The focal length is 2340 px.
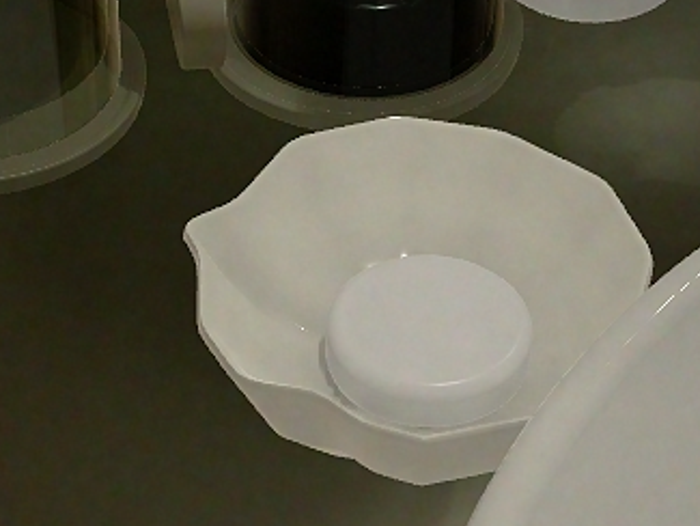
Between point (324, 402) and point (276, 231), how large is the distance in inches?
2.45

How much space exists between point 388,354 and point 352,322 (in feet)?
0.040

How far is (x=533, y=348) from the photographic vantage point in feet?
1.643

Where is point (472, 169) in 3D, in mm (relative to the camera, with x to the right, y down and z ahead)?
(27, -21, 519)

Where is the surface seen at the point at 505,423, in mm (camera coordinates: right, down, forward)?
(30, 31, 449)

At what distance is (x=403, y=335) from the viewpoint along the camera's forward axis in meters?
0.487

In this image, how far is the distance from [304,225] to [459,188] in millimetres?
36

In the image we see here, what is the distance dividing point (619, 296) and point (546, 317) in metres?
0.021

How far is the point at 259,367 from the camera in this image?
0.481 metres

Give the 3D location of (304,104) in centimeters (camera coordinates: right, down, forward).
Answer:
(-1.1, -3.9, 57.7)

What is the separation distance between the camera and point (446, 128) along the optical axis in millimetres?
518

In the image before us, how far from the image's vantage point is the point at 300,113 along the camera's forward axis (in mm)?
571

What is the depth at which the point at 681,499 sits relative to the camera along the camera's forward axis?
460 mm

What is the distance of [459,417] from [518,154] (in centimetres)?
6.6

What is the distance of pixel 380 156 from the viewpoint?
0.520 meters

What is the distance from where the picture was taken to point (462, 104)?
1.891 ft

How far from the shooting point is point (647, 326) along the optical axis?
45.4 cm

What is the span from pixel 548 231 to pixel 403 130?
0.040 meters
